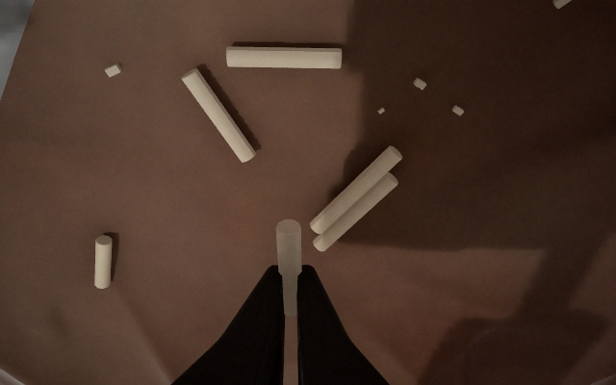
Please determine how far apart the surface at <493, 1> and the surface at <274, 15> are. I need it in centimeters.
In the real scene, the surface at <493, 1> and the surface at <274, 15> are separated by 4.9 cm, point to point.
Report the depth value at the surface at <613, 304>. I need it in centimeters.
The distance from the camera to the surface at <613, 304> is 16.7 cm.
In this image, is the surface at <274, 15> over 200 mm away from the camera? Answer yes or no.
no
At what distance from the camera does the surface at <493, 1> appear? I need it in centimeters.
The depth of the surface at <493, 1> is 11.3 cm.
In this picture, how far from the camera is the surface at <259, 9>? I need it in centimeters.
The surface at <259, 9> lies at roughly 11.4 cm from the camera.
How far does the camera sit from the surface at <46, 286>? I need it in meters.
Measured from the camera, the surface at <46, 286> is 0.159 m away.
